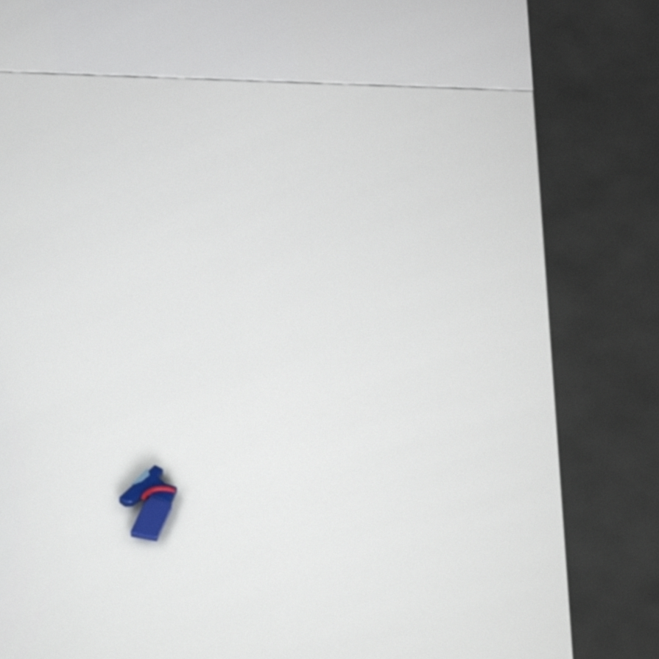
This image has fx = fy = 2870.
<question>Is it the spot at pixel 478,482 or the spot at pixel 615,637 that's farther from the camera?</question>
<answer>spot at pixel 615,637</answer>
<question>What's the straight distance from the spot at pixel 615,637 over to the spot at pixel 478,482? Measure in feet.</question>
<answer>2.6</answer>
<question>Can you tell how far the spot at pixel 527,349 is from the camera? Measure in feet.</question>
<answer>6.0</answer>
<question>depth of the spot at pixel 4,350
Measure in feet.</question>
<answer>5.9</answer>
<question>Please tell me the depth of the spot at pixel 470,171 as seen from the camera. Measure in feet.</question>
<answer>6.3</answer>
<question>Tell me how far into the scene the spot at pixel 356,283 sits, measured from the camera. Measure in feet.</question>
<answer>6.1</answer>
